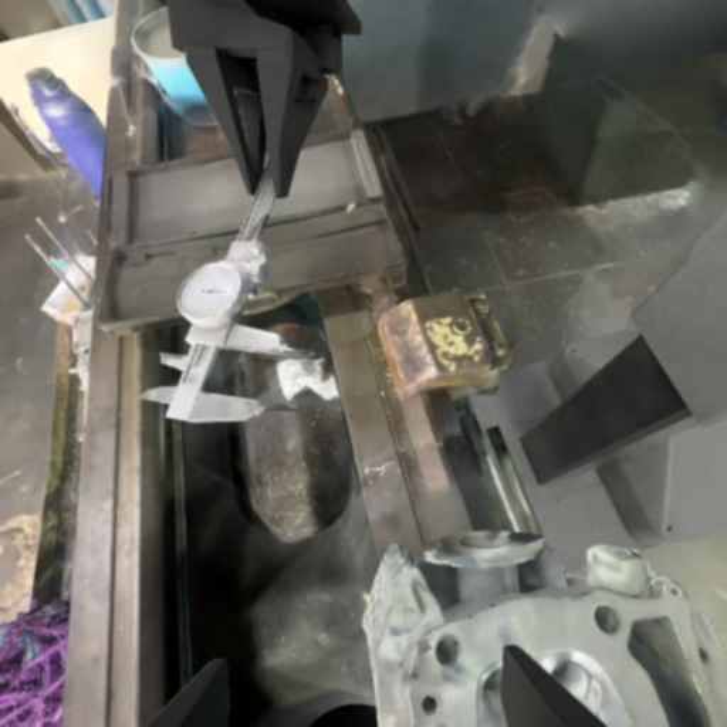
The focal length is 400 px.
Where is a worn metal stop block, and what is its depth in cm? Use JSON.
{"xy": [453, 359], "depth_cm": 34.1}
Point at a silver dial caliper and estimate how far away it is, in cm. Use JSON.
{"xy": [212, 331], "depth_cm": 22.4}
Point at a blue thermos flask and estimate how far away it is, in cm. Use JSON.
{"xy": [74, 132], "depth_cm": 78.1}
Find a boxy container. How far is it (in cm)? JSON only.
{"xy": [85, 294], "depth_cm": 76.3}
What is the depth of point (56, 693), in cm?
52.2
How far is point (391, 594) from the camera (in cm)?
22.0
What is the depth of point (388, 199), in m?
1.083
